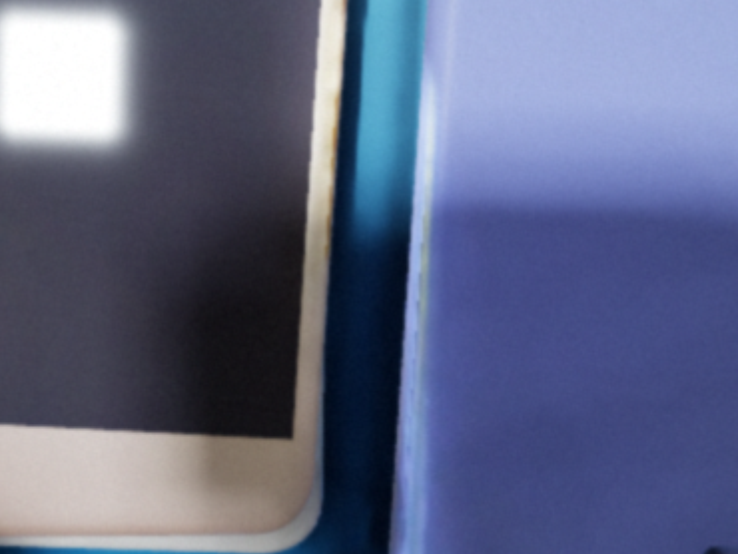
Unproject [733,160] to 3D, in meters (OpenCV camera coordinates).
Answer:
(0.043, -0.014, 0.151)

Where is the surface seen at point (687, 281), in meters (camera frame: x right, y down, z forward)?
(0.038, 0.001, 0.151)

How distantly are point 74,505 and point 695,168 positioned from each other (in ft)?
0.276

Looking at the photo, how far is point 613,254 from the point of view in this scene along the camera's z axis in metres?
0.150

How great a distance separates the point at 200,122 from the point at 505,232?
38 millimetres

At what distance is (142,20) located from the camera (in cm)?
14.9

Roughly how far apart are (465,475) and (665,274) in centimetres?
3.4

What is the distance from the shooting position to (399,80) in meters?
0.163

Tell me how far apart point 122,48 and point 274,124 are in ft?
0.066

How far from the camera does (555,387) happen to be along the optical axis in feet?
0.490

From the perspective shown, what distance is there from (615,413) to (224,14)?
0.217 feet

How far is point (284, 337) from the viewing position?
0.150m

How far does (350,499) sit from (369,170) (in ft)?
0.140

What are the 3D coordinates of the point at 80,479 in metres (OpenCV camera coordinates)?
(-0.035, 0.024, 0.150)

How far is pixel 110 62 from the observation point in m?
0.148

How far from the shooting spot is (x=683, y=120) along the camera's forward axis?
0.150 meters

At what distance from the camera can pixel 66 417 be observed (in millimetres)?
149

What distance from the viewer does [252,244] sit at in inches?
5.89
